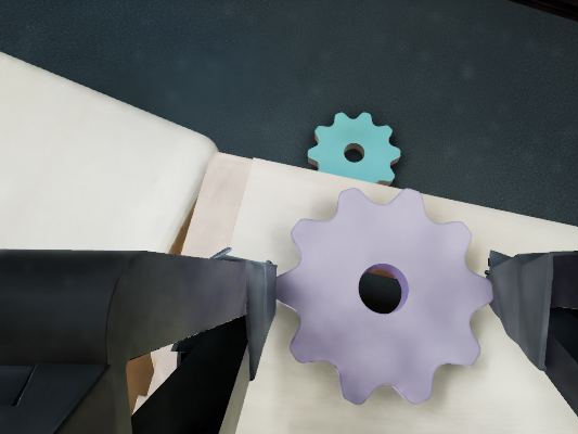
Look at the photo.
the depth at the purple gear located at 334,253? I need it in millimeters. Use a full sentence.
The purple gear located at 334,253 lies at roughly 111 millimetres from the camera.
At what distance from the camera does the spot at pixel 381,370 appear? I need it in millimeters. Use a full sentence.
The spot at pixel 381,370 has a depth from the camera of 104 millimetres.
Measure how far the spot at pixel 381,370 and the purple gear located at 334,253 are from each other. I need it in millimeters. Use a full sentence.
The distance of the spot at pixel 381,370 from the purple gear located at 334,253 is about 29 millimetres.
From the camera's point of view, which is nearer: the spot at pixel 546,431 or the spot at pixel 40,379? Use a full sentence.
Of the spot at pixel 546,431 and the spot at pixel 40,379, the lower depth value goes to the spot at pixel 40,379.
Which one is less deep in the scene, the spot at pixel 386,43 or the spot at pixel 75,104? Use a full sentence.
Between the spot at pixel 386,43 and the spot at pixel 75,104, the lens is nearest to the spot at pixel 75,104.
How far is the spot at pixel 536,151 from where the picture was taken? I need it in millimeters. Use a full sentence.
In this image, the depth of the spot at pixel 536,151 is roughly 265 millimetres.
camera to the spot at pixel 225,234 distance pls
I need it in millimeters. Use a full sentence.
The spot at pixel 225,234 sits 130 millimetres from the camera.
